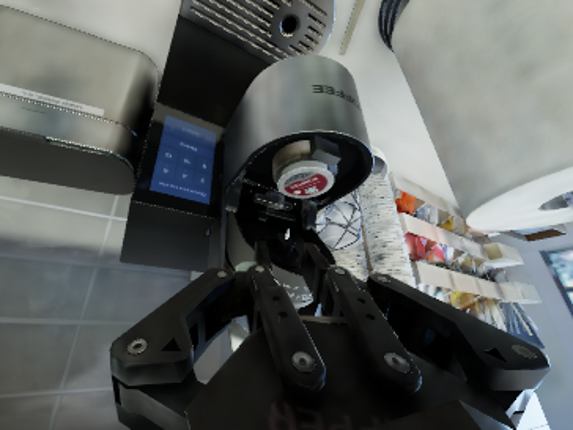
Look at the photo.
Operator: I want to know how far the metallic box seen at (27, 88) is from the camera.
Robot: Maybe 27.1 cm.
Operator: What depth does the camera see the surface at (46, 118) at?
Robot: Maybe 26.8 cm.
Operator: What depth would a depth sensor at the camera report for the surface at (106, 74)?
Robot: The surface at (106, 74) sits about 33.5 cm away.
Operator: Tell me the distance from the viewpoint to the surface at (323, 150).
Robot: That's 21.2 cm.
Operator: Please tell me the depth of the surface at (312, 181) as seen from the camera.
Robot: The surface at (312, 181) sits about 23.1 cm away.
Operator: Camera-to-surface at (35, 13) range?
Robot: 31.5 cm, roughly.
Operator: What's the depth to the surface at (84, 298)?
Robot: Maybe 40.2 cm.
